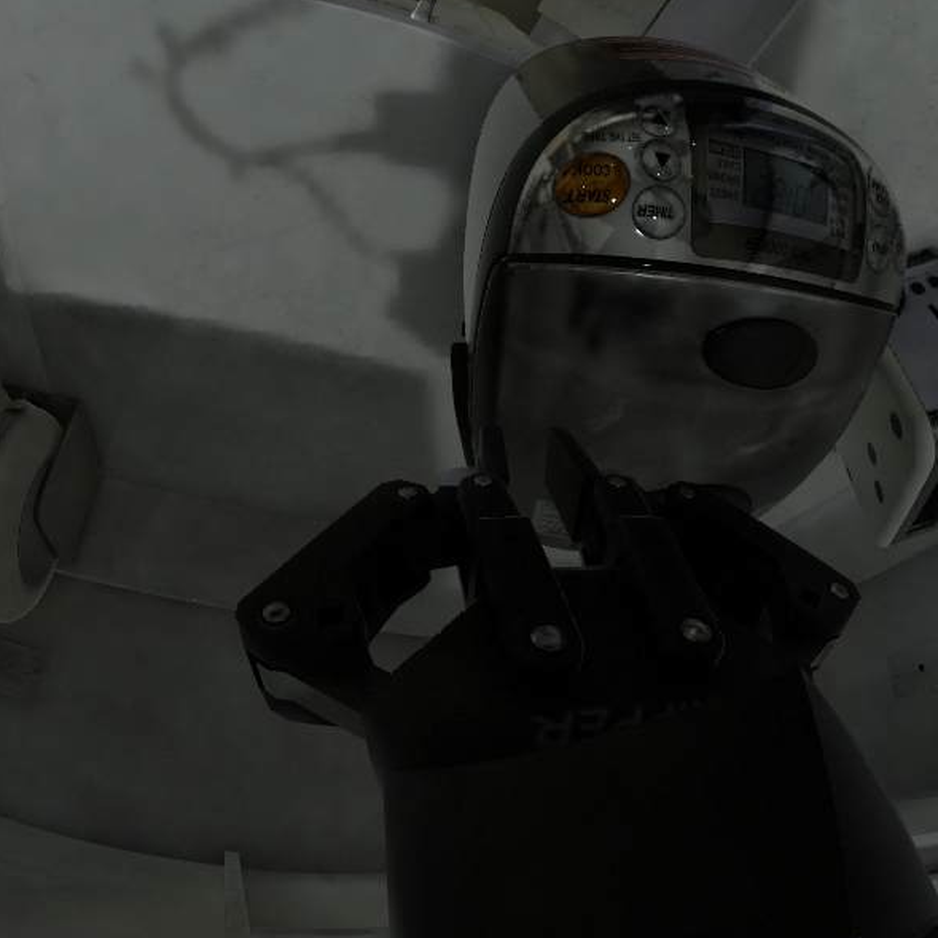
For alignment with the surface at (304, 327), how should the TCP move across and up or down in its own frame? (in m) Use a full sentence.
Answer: Move the gripper 0.141 m to the left and 0.016 m down.
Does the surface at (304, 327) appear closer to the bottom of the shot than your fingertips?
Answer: No.
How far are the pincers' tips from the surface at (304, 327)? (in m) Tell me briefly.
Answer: Something like 0.315 m.
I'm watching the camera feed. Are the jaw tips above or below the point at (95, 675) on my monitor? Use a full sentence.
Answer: The jaw tips appear above the point at (95, 675) in the frame.
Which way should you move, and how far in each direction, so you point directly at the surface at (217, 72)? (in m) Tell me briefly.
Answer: Translate 0.163 m to the left and 0.186 m up.
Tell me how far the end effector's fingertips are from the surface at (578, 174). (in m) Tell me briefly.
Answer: Around 0.100 m to the surface at (578, 174).
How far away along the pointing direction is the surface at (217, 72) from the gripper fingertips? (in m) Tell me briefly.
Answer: Roughly 0.167 m.
